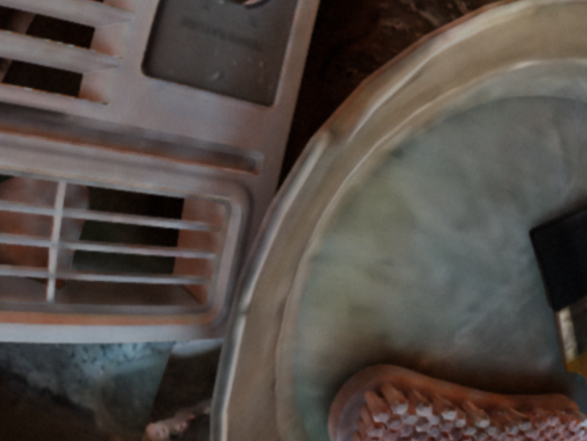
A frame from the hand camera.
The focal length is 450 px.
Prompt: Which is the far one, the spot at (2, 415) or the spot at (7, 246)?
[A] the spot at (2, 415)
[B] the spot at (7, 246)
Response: [A]

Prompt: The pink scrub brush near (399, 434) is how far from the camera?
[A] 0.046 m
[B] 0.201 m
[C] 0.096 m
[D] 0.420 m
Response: [B]

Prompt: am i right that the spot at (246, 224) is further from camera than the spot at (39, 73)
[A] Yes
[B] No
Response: [B]

